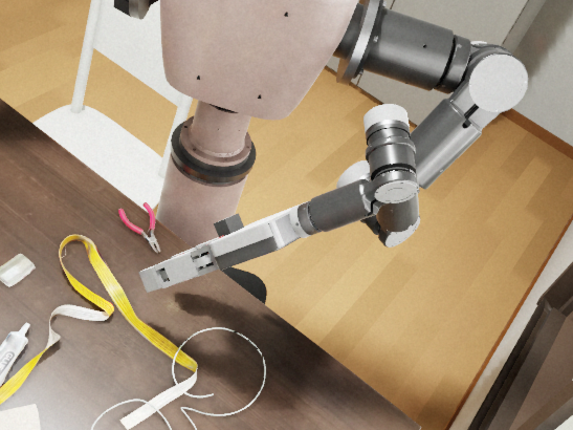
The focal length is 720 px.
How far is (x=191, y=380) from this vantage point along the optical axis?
3.694 ft

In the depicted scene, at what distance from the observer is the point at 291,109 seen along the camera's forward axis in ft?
3.907

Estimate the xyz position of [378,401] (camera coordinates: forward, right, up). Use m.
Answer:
(1.214, 0.156, -0.314)

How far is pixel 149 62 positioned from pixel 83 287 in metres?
0.731

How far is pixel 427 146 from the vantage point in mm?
1119

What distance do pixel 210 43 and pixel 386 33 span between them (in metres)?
0.271

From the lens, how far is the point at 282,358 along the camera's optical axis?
1.217m

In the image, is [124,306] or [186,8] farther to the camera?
[124,306]

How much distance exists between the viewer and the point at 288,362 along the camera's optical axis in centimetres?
121.5

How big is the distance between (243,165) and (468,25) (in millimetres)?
1666

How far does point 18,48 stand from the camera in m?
2.725

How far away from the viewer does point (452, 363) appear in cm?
230.6

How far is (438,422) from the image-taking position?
2.144 metres

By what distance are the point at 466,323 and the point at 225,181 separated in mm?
1395

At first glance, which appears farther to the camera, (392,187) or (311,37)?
(311,37)

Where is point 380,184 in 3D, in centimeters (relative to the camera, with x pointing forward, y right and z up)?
(91.5, 12.0, 3.9)

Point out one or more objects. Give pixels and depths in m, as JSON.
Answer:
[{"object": "red handled pliers", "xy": [152, 224], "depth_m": 1.317}, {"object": "small clear box", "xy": [10, 271], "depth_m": 1.162}]

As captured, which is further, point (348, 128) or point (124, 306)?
point (348, 128)
